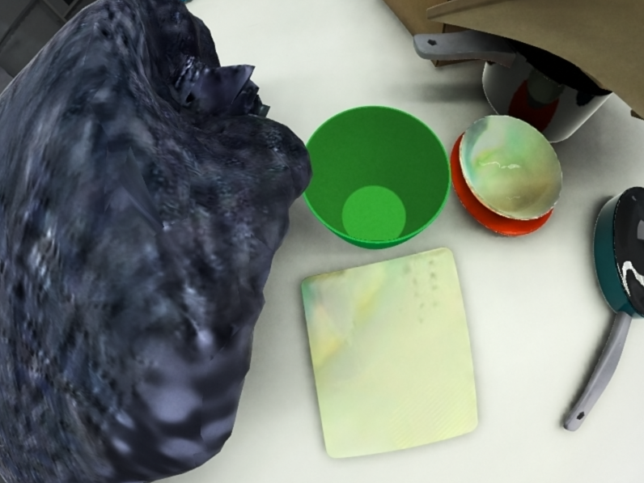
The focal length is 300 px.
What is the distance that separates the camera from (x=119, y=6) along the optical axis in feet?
0.23

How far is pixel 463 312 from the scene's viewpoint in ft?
0.61

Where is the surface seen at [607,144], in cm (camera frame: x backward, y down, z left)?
(-19.4, -9.4, -29.9)

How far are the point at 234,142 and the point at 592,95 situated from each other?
9.21 inches

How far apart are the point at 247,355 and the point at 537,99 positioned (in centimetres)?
24.3

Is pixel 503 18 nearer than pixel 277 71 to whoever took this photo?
Yes

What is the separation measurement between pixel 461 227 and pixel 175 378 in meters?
0.20

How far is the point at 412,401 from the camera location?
0.583ft

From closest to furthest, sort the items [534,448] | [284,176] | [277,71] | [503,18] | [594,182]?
1. [503,18]
2. [284,176]
3. [534,448]
4. [594,182]
5. [277,71]

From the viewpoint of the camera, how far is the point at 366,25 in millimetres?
270

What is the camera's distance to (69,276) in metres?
0.07

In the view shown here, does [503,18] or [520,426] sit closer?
[503,18]

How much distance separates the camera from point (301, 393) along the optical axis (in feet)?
0.65

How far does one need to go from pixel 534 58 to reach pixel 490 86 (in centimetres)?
9.2

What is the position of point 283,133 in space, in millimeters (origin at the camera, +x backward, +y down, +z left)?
(-113, -43, 15)

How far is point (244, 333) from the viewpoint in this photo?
0.275 ft

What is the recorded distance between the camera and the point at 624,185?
0.18 metres
